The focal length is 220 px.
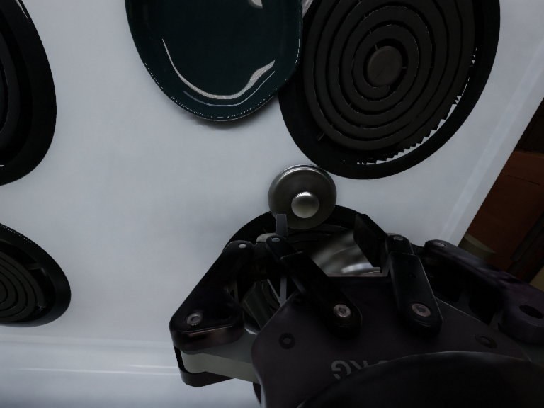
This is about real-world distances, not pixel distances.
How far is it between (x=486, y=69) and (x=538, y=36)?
4.7 centimetres

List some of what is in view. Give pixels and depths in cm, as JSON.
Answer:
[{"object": "kettle lid", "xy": [302, 202], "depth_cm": 21.3}]

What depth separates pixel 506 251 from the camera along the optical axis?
1.555 ft

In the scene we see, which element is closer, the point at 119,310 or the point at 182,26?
the point at 182,26

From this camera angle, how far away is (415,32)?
0.175 metres

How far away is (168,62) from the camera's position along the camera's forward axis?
181mm

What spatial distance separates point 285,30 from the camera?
0.174 metres

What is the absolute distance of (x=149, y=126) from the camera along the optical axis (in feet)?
0.688

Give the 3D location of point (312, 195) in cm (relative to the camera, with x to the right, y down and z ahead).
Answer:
(3.9, -0.9, 21.2)

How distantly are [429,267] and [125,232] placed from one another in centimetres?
29.8

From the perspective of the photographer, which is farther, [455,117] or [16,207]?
[16,207]

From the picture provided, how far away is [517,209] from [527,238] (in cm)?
14.2

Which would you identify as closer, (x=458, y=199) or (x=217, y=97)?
(x=217, y=97)

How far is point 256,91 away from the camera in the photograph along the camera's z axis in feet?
0.630

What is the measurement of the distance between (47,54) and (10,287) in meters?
0.295

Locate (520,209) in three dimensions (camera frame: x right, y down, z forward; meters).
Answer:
(0.520, 0.011, 0.454)

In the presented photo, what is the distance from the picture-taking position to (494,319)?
0.084m

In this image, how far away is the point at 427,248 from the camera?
115 mm
